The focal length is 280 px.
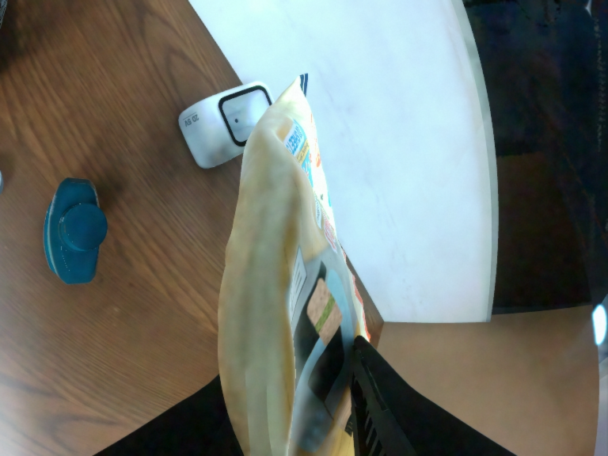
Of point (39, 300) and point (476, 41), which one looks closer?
point (39, 300)

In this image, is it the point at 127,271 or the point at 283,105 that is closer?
the point at 283,105

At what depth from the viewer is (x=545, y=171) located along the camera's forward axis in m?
0.39

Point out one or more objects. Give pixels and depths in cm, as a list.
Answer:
- teal mouthwash bottle [77, 243]: 11.6 cm

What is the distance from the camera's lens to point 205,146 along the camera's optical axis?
34.6 cm

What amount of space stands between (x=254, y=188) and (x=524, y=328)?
0.97 metres

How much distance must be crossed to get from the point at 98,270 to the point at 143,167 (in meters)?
0.14

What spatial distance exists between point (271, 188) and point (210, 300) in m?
0.36

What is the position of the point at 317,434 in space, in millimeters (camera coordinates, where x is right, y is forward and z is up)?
(4, 65, -58)

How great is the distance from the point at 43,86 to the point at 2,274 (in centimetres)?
20.2

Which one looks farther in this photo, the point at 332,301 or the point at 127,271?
the point at 127,271

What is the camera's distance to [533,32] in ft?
0.79

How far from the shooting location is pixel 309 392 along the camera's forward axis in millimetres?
62

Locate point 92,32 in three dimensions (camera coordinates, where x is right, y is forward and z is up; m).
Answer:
(-0.268, 0.224, 0.248)

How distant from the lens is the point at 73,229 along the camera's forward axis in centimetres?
11.4

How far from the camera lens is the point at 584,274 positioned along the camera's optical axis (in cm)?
49.3

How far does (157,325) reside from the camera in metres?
0.31

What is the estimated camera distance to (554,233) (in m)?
0.47
